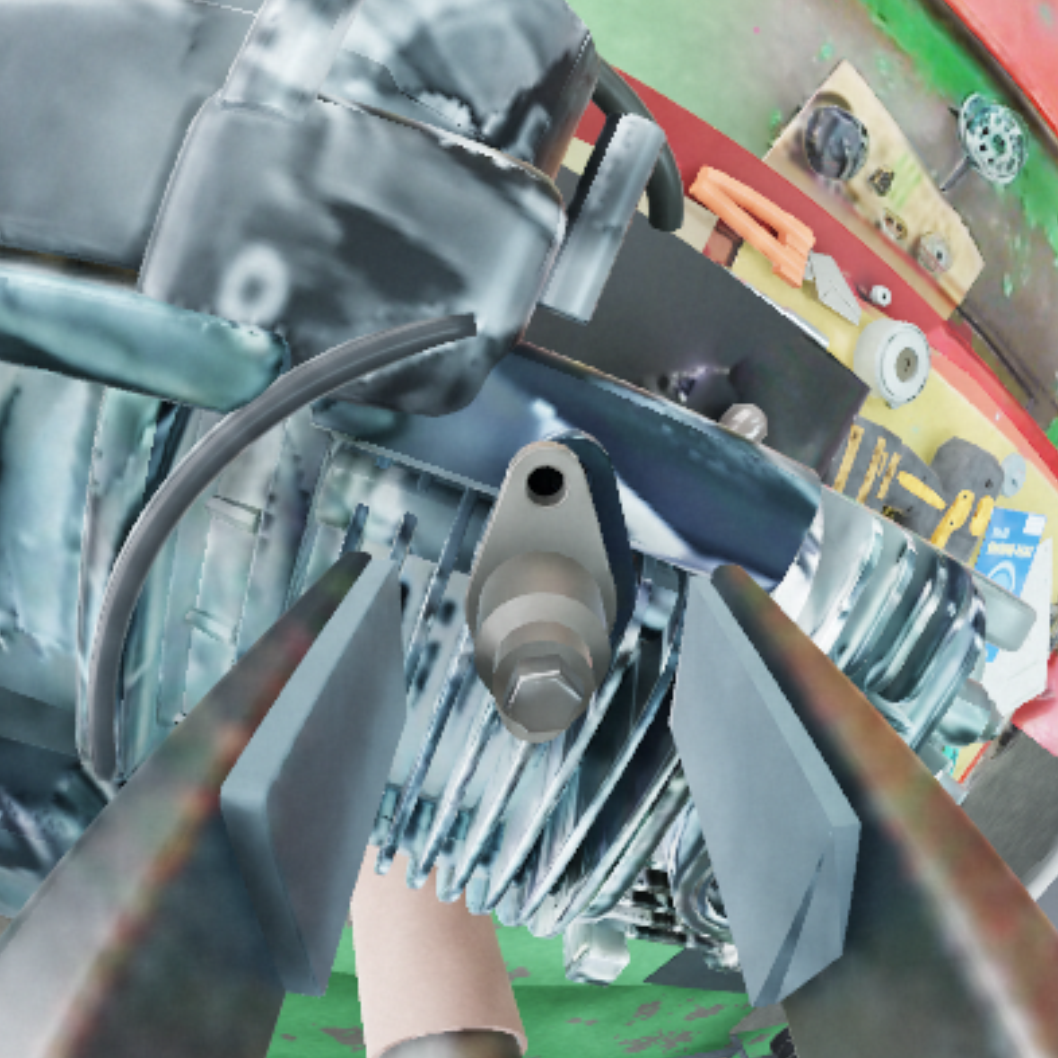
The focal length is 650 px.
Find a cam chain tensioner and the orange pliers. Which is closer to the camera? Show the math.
Cam chain tensioner: at (558, 650), depth ≈ 6.7 cm
Orange pliers: at (709, 189), depth ≈ 37.9 cm
Compare the depths: 6.7 < 37.9
Answer: cam chain tensioner
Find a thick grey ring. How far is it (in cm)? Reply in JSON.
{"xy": [905, 345], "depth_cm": 45.8}
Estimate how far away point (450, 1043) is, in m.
0.533
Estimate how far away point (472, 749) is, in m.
0.115
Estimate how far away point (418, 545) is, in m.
0.108
